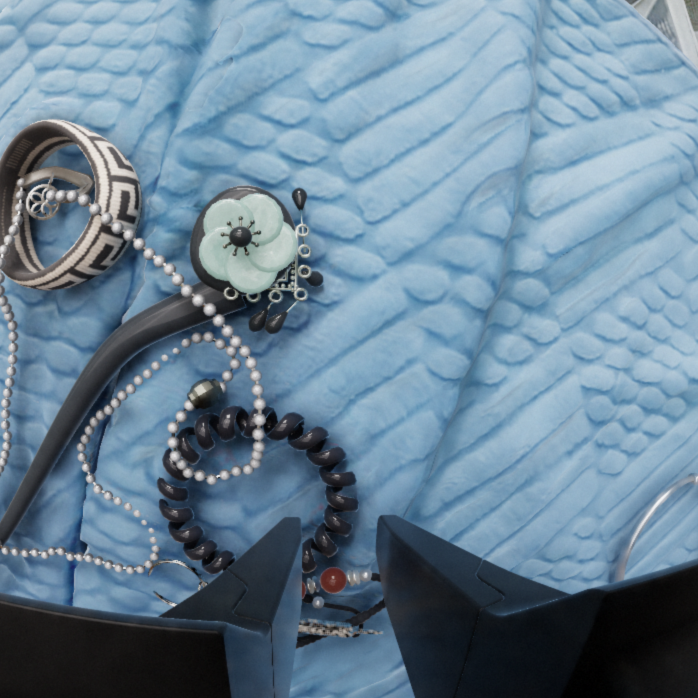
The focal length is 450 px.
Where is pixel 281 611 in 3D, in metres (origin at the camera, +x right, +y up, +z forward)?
(-0.009, -0.038, 0.057)

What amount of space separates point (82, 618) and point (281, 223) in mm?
91

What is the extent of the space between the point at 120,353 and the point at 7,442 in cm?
5.2

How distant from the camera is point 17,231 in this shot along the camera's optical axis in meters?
0.10

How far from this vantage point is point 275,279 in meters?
0.10

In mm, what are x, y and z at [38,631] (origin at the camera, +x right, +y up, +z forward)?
(-26, -23, 26)

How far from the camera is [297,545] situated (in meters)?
0.08

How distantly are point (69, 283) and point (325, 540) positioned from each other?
0.322ft

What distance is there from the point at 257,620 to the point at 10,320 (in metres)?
0.10

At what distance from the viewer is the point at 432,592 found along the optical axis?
0.217 feet

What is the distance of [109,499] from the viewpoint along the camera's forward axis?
112 millimetres

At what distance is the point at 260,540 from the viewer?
0.08m

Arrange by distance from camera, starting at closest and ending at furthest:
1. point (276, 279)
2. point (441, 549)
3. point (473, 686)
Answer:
point (473, 686)
point (441, 549)
point (276, 279)

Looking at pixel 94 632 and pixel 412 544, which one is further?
pixel 412 544

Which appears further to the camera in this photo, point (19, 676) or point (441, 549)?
point (441, 549)

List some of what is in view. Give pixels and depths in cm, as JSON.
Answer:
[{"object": "red bead bracelet", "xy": [336, 580], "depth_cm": 11.5}, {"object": "black coil hair tie", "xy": [279, 433], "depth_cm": 11.0}, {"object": "silver bangle", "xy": [648, 515], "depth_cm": 13.4}, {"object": "silver bead necklace", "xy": [210, 390], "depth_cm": 10.9}, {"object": "black hair stick", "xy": [236, 248], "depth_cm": 9.9}]

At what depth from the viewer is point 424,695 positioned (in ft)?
0.21

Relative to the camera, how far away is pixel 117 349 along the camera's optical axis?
0.10 metres
